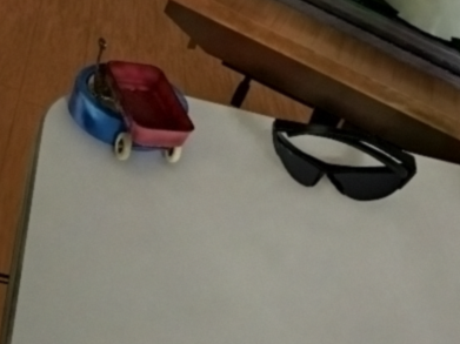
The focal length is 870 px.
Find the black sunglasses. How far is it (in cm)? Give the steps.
Position in the image: (358, 180)
Edges: (273, 143), (410, 180)
Apparent span = sqrt((410 - 273)^2 + (180 - 143)^2) = 142 px
Real span: about 13.0 cm
Depth = focal length * real span / apparent span = 870 * 13.0 / 142 = 79.6 cm
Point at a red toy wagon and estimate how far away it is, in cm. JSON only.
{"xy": [142, 88], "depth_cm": 73.7}
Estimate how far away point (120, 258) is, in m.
0.59
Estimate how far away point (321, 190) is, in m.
0.77
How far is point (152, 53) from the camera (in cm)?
240.7
